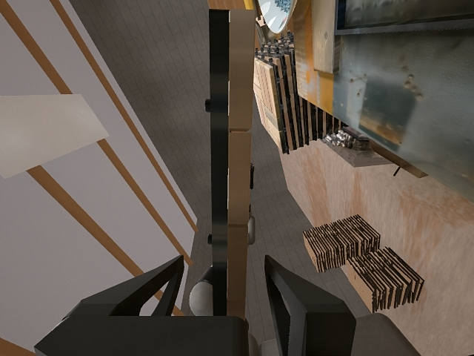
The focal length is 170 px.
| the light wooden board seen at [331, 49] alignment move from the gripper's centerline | 160 mm to the right; 241 mm up |
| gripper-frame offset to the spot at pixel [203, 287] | 78 mm to the left; 275 mm down; 258 mm forward |
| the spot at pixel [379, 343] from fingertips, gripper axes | 270 mm to the right; 260 mm down; 119 mm forward |
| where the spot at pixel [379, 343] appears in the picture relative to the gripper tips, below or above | below |
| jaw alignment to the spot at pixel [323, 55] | 159 mm to the right; 243 mm up |
